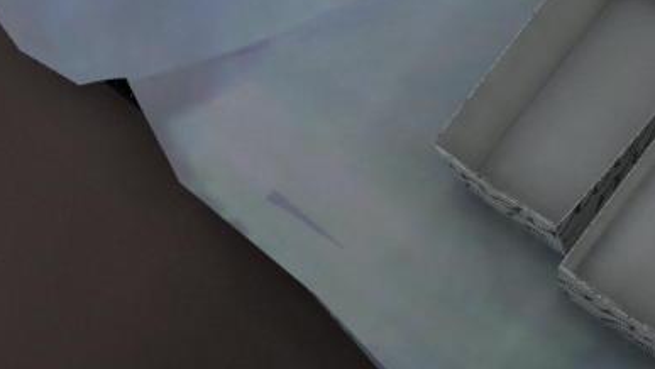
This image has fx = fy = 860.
The scene depth at the surface at (388, 210) is 35.5 cm.
The camera is separated from the surface at (359, 39) by 39.4 cm.
From the lens, the surface at (285, 346) is about 37.4 cm away.
